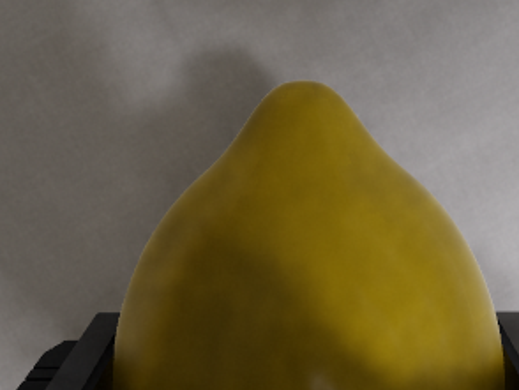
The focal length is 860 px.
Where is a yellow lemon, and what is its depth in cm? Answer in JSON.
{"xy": [330, 325], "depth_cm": 11.0}
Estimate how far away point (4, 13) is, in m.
0.185
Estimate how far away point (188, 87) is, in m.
0.187
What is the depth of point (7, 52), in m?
0.187
